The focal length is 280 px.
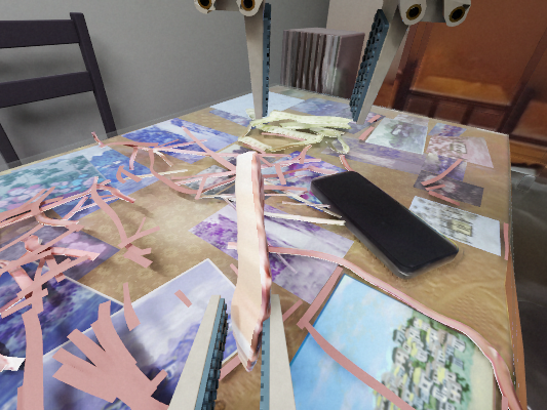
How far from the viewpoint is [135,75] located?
1327 mm

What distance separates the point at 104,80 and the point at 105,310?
1.33 metres

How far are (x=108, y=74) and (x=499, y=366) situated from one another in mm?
1509

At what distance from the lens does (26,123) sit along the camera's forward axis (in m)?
1.05

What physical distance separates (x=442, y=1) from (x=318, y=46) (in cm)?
114.8

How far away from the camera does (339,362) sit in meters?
0.20

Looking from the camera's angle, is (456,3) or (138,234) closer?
(456,3)

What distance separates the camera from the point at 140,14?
124.6 cm

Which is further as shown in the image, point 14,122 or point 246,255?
point 14,122

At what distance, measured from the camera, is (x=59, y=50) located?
1.05m

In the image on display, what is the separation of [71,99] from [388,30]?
1.38 meters

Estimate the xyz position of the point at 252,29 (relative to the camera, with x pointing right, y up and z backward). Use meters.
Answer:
(-0.010, 0.082, -0.133)

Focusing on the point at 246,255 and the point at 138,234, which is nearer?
the point at 246,255

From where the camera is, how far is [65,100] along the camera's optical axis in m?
1.13

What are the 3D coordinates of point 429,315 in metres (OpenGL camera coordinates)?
(0.132, -0.093, -0.241)

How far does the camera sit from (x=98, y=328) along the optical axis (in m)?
0.20

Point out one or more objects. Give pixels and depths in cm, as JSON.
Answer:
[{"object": "black phone", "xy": [393, 244], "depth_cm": 29.2}, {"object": "dark chair", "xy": [48, 30], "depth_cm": 91.0}, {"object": "pink strip", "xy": [502, 368], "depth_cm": 21.1}]

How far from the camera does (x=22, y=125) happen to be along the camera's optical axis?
1.04m
